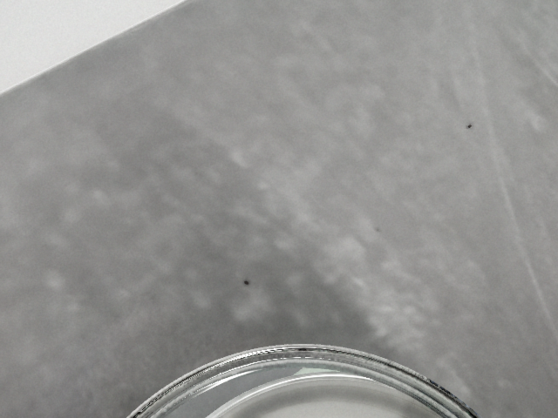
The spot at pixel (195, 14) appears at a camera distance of 55.3 cm.
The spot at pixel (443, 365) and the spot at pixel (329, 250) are 10.9 cm apart.
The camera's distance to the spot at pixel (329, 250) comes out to 41.4 cm.
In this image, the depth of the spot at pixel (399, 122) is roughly 47.4 cm.
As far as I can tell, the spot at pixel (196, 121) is 48.3 cm from the camera.
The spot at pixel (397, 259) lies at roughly 40.8 cm from the camera.
